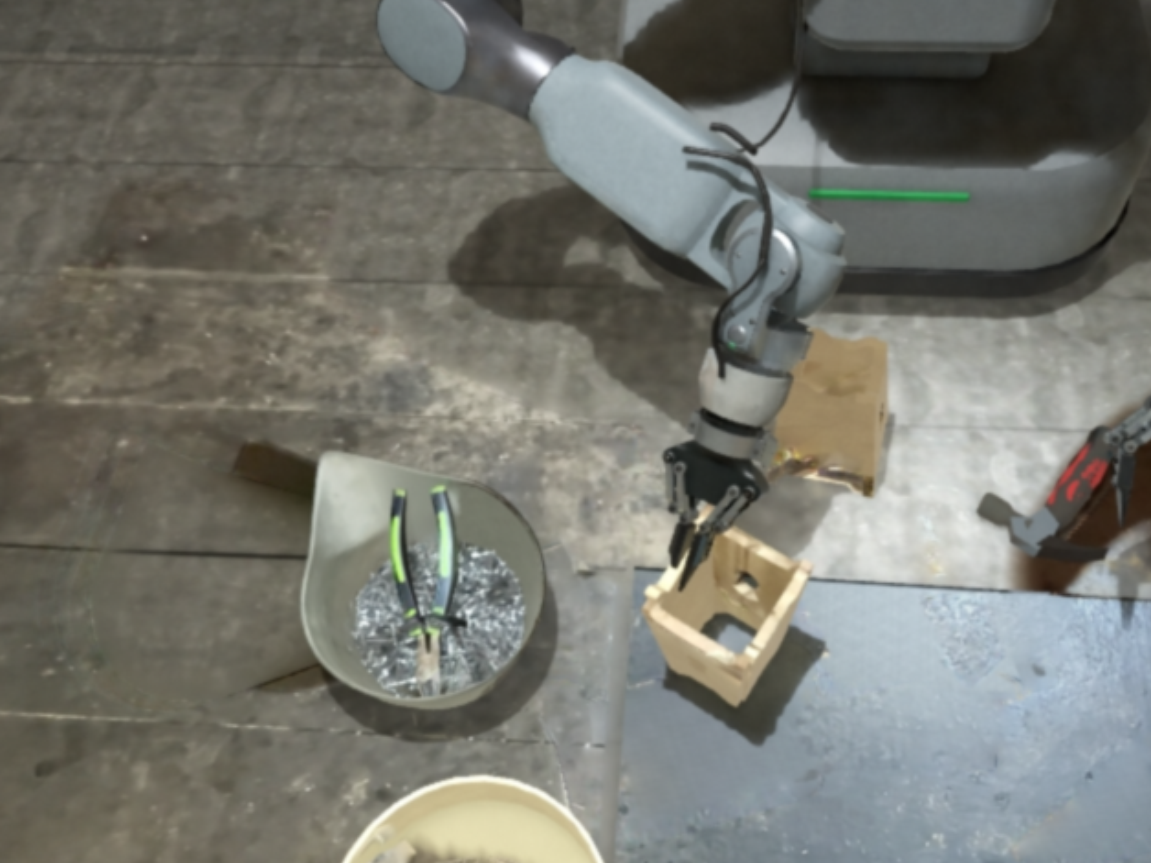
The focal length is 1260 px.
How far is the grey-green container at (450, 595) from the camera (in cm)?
119.2
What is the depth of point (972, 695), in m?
1.190
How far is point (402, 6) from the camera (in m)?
1.039
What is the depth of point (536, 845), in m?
1.125
